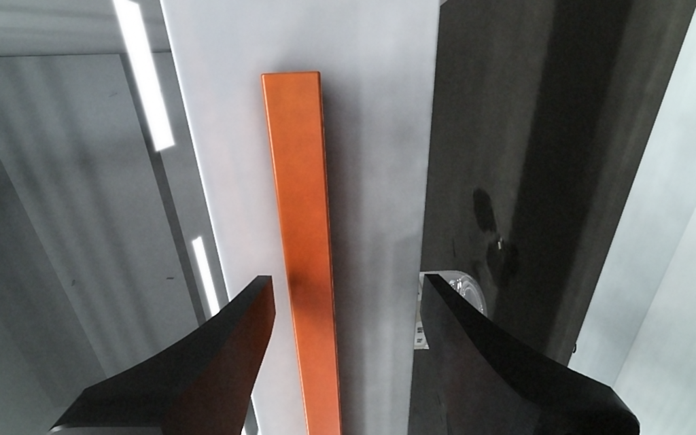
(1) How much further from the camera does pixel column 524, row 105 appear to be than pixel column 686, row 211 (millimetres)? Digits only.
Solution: 114
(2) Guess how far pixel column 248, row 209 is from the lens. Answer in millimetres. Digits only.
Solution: 142
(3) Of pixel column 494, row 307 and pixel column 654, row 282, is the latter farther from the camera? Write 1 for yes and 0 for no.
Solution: 0
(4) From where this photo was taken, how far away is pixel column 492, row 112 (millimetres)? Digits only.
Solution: 282
